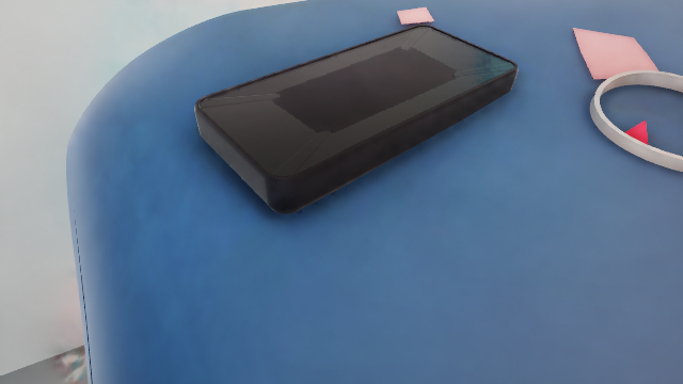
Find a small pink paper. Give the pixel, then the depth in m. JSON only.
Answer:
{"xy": [422, 16], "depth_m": 0.304}

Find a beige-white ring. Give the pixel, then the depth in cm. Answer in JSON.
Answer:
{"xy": [626, 141], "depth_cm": 20.8}

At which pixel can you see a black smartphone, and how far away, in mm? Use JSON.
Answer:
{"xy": [383, 107], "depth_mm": 208}

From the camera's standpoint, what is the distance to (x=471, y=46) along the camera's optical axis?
260mm

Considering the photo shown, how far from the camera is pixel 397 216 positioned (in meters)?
0.181

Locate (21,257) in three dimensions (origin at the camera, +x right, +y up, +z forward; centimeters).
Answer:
(-54.2, -11.1, 73.4)

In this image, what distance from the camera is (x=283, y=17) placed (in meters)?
0.313

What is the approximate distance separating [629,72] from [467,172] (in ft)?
0.439

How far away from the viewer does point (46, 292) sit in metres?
0.803

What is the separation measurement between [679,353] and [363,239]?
10.9 cm

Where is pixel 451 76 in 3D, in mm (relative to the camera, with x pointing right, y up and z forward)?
(59, 62, 233)

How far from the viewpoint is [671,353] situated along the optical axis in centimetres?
13.7

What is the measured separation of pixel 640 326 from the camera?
5.67 inches

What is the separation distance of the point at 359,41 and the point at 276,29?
6.0 cm

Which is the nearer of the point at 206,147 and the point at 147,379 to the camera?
the point at 147,379

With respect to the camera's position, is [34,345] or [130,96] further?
[34,345]

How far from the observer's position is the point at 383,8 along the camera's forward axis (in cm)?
32.2

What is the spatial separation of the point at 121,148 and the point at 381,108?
133 mm

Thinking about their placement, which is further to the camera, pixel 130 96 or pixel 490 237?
pixel 130 96

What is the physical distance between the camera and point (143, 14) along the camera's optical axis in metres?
0.583
